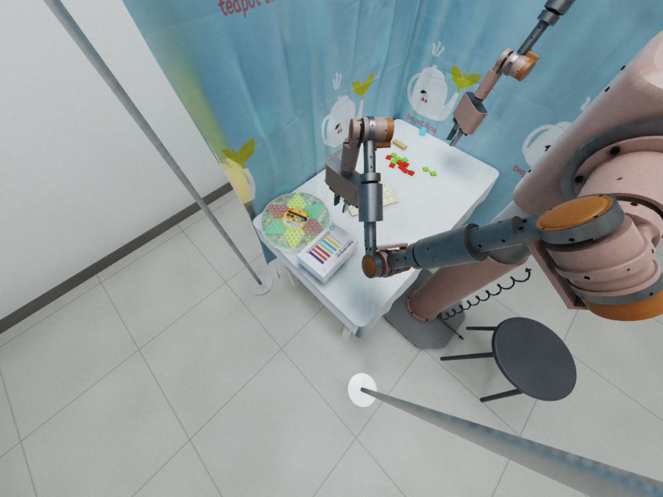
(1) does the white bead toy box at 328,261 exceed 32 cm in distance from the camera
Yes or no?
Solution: yes
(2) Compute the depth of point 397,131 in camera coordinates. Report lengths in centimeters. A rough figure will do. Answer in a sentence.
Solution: In this image, the depth of point 397,131 is roughly 123 cm.
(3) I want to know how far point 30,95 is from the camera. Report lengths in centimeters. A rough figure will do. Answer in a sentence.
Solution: The photo places point 30,95 at a depth of 96 cm.
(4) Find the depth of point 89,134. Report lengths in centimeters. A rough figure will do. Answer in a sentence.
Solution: Measured from the camera, point 89,134 is 116 cm away.
